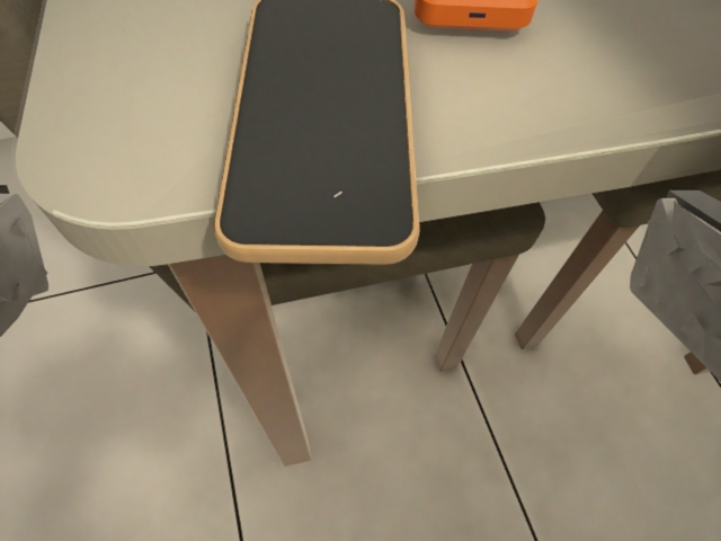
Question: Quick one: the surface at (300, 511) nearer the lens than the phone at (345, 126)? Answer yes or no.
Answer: no

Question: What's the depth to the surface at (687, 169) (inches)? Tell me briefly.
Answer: In camera coordinates, the surface at (687, 169) has a depth of 10.0 in.

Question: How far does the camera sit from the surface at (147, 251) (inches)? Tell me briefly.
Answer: Looking through the camera, the surface at (147, 251) is about 8.4 in away.

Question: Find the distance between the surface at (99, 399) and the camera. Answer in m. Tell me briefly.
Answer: Along the camera's viewing axis, the surface at (99, 399) is 0.913 m out.

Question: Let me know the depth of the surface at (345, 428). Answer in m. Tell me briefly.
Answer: The surface at (345, 428) is at a depth of 0.898 m.

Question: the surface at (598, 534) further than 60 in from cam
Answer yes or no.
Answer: no

